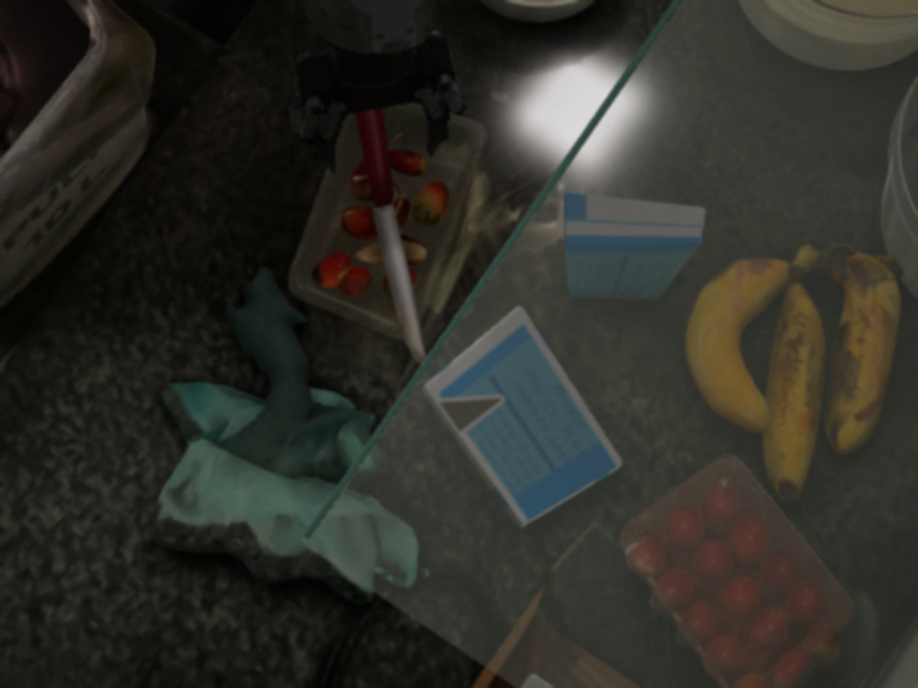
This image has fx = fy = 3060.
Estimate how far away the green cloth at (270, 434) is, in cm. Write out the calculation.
Actual span: about 18.6 cm
Endpoints: (261, 580), (280, 291)
Span in pixels = sqrt((280 - 261)^2 + (580 - 291)^2) = 290 px
Depth = focal length * actual span / span in pixels = 3060 * 18.6 / 290 = 196.3 cm
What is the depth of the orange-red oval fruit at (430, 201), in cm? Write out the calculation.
Actual span: about 2.9 cm
Endpoints: (430, 183), (430, 226)
Span in pixels = 226 - 183 = 43 px
Depth = focal length * actual span / span in pixels = 3060 * 2.9 / 43 = 206.4 cm
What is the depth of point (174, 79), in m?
1.987
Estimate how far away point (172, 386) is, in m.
1.924
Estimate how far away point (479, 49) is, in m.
1.998
